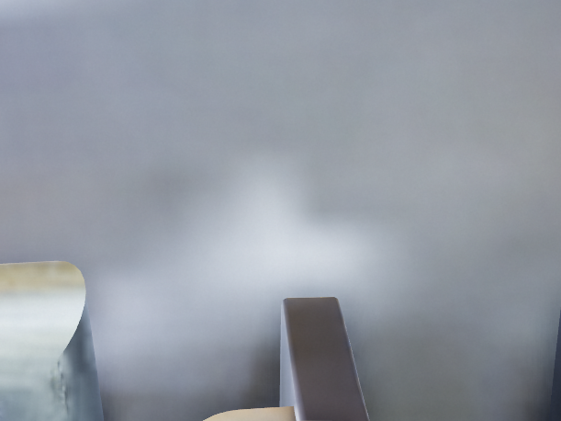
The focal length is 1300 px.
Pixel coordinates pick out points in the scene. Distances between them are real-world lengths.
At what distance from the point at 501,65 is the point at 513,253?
36 millimetres

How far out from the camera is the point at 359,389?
0.14 meters

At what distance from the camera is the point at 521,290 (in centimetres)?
18.6

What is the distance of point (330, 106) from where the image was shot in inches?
8.08

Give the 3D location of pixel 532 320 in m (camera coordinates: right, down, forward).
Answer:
(0.035, 0.015, 0.183)

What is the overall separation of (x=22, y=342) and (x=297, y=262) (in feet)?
0.19

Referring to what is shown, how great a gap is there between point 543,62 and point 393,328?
57 mm

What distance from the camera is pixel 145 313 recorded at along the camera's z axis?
18.1cm

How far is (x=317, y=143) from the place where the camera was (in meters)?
0.20

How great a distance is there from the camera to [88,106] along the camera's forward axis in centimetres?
20.3

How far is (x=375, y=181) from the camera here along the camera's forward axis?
0.20m

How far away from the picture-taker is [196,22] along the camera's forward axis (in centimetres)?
21.5

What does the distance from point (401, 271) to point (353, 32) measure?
0.05 m

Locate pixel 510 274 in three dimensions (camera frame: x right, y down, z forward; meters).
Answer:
(0.033, 0.009, 0.188)

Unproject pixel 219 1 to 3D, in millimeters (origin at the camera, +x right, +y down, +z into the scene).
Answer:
(-10, -35, 218)

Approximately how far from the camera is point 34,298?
0.14 metres

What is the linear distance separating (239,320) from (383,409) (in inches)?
0.93
